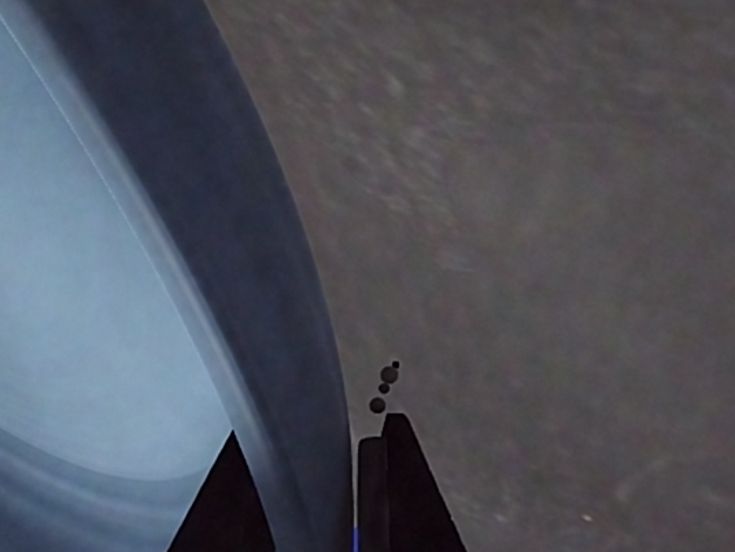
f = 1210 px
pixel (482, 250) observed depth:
10.3 inches.
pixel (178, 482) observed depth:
6.5 inches.
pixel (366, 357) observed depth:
12.6 inches.
